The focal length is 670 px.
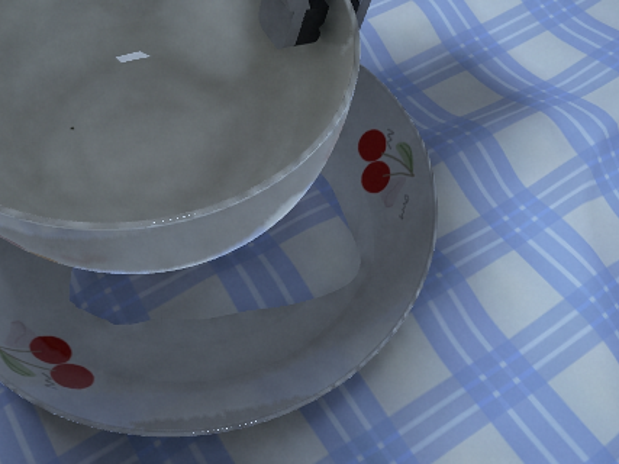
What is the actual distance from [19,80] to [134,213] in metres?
0.07

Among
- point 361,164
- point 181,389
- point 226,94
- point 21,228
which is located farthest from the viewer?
point 361,164

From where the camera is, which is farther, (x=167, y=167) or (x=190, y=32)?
(x=190, y=32)

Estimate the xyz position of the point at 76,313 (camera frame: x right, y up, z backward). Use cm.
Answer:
(-8.8, -3.1, -25.2)

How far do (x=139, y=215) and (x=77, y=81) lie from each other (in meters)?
0.06

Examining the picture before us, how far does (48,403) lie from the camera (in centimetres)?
21.0

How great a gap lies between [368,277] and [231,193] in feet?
0.22

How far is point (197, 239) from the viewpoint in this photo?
0.18m

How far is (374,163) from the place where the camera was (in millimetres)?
287

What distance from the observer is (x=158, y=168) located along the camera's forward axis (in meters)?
0.24

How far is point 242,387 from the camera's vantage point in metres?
0.23

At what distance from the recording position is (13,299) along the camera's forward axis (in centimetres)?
24.7

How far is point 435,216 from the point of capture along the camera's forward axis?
0.834 feet

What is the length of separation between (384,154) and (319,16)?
79mm

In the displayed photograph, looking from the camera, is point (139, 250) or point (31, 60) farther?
point (31, 60)

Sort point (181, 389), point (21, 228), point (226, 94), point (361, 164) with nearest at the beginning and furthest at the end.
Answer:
point (21, 228) < point (181, 389) < point (226, 94) < point (361, 164)

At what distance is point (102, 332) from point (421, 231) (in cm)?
12.6

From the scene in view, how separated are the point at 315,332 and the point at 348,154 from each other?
85 mm

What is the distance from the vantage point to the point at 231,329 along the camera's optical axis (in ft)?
0.83

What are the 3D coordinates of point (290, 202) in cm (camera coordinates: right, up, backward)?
(-0.6, 0.9, -19.6)

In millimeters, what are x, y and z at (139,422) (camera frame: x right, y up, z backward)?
(-54, -61, -213)

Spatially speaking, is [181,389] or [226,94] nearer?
[181,389]

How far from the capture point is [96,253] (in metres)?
0.18
